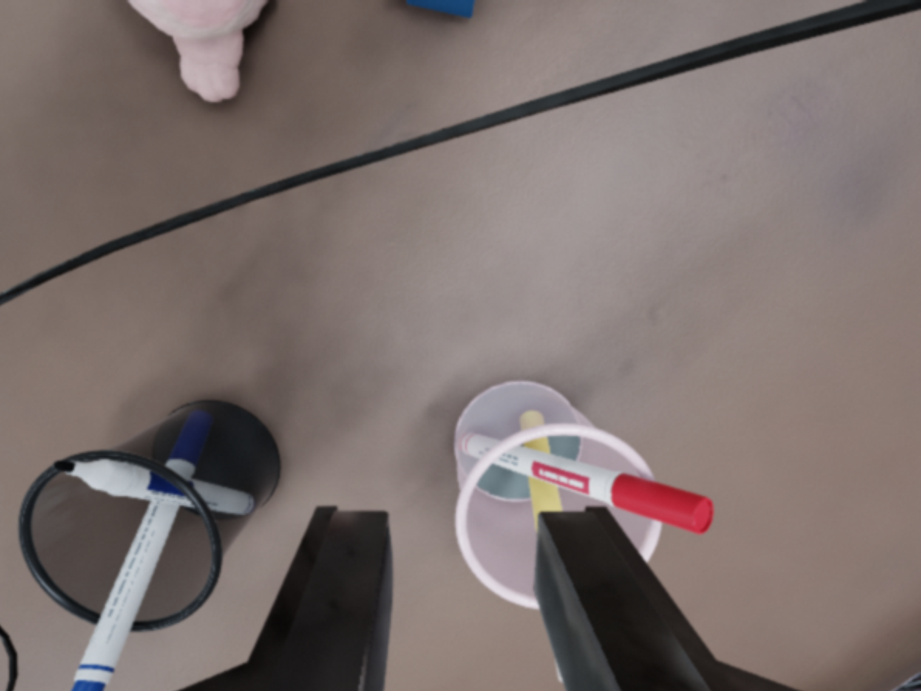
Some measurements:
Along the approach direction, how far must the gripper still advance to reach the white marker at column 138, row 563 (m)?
0.106 m.

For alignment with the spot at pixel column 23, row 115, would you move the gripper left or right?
Left.

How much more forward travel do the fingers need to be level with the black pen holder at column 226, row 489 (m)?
0.122 m.

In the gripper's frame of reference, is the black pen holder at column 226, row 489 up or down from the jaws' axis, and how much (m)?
Down by 0.049 m.

